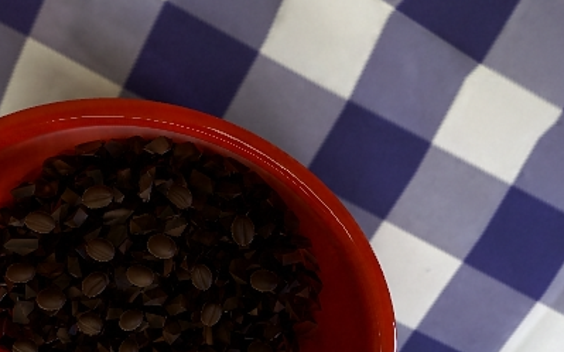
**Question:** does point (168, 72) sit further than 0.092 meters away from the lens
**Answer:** Yes

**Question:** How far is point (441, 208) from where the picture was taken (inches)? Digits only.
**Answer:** 7

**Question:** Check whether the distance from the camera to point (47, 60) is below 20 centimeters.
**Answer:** Yes

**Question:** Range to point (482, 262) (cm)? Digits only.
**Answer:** 18

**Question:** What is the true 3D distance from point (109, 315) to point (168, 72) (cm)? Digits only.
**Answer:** 10

